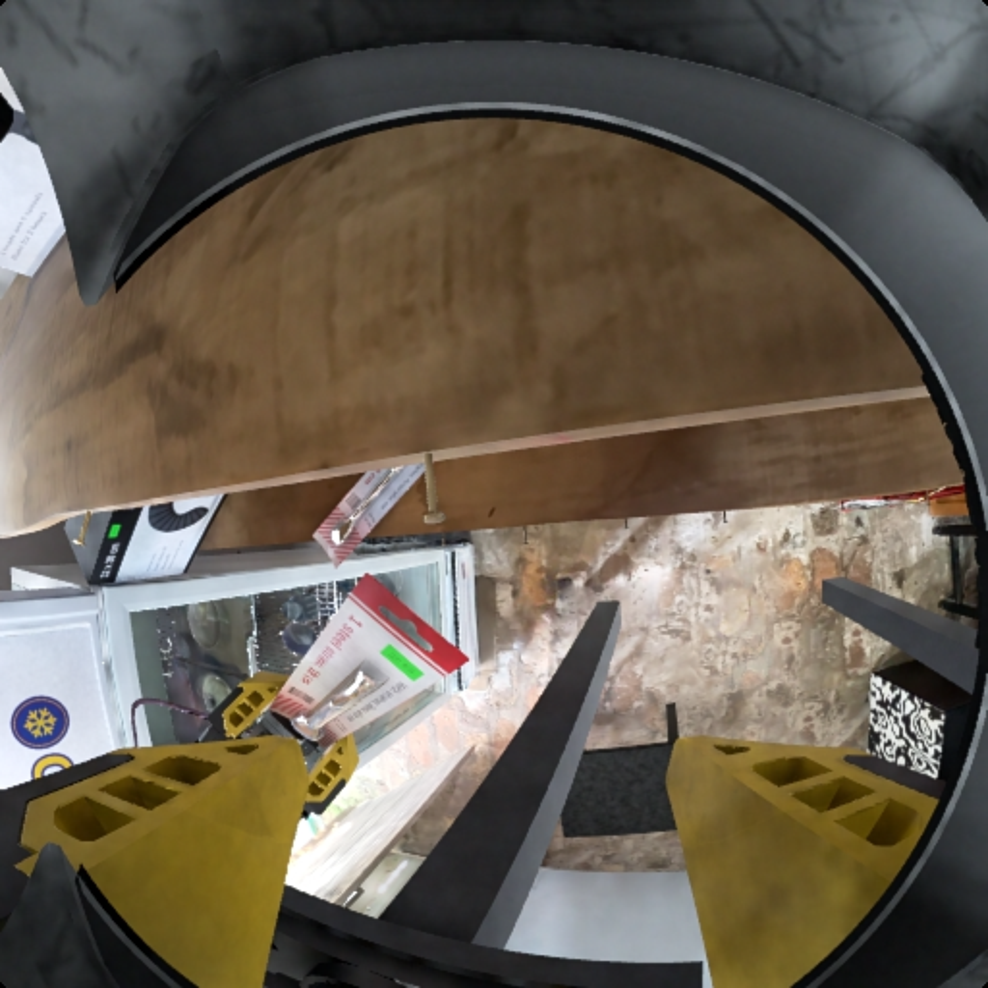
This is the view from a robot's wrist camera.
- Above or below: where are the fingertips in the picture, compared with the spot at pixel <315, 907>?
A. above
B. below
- A
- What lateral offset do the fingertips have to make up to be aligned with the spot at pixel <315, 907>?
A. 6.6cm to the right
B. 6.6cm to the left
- B
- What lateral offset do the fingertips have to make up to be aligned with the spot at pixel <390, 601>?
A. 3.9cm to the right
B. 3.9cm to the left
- B
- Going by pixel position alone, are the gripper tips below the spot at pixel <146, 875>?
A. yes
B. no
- B
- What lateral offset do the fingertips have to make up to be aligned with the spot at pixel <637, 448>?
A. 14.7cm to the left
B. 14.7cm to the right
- B
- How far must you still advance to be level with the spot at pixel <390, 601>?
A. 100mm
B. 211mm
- A
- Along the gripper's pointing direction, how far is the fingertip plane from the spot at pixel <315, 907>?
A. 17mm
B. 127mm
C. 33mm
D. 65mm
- A
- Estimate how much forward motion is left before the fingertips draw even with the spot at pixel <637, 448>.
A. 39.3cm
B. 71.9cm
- A
